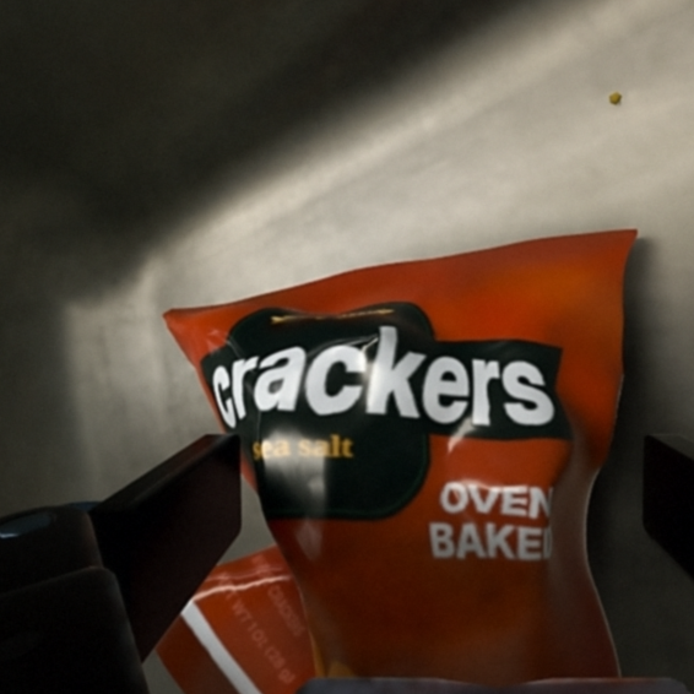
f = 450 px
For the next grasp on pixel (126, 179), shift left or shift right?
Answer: Left
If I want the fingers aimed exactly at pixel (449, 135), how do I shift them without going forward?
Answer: 0.2 in to the right, 3.6 in up
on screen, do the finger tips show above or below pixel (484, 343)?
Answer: Below
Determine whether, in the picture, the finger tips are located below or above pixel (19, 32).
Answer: Below
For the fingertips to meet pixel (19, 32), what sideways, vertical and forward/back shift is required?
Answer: 4.6 in to the left, 4.4 in up, 0.8 in forward
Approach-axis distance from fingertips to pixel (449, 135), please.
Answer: ~1.4 in
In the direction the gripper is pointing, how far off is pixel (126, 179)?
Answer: ~3.0 in
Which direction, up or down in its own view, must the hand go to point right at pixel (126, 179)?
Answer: Up
